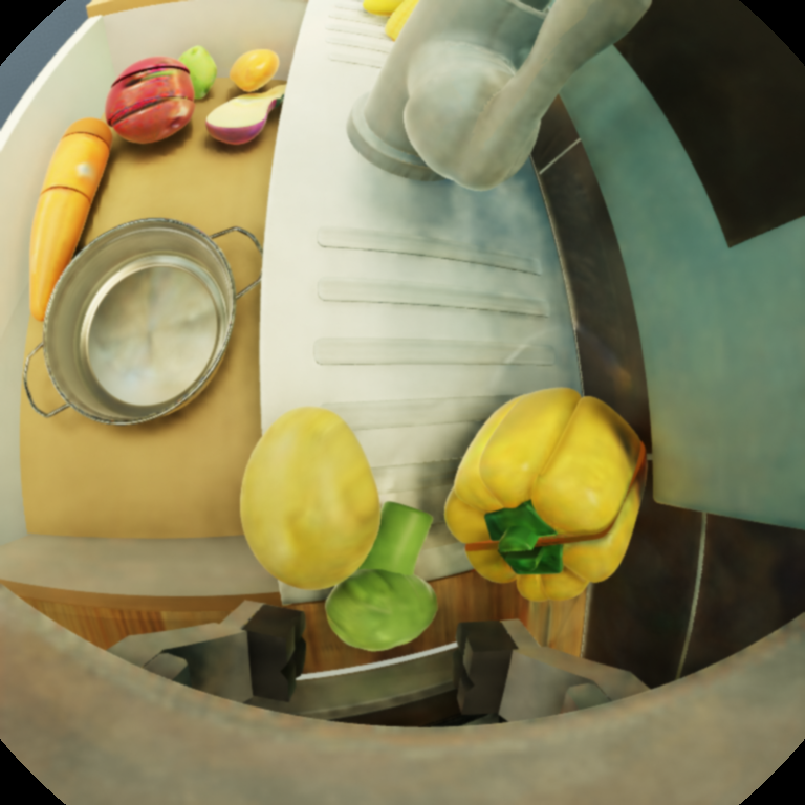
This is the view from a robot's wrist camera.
> If I wanted my jaws lined up with the halved eggplant, how far would I slide sideways in m?
left: 0.094
> Determine the left-right offset of the orange carrot near 83,170 from the fingertips. In m, please.
left: 0.167
> to get to point 167,155, which way does the gripper go and how far on each axis
In m, please.
left: 0.143, up: 0.224, forward: 0.057
> Up-down offset from the TCP line to the orange carrot near 83,170, per the wrist camera in m?
up: 0.187
> How far left or right should I steer the arm to line up with point 36,493 in m?
left: 0.184
> Figure out the distance from the fingertips to point 49,547. In m, please.
0.161
> how much further forward from the jaw tips to the orange carrot near 83,170
In m, please.
0.016
> how far till the fingertips are even with the halved eggplant
In m, please.
0.051
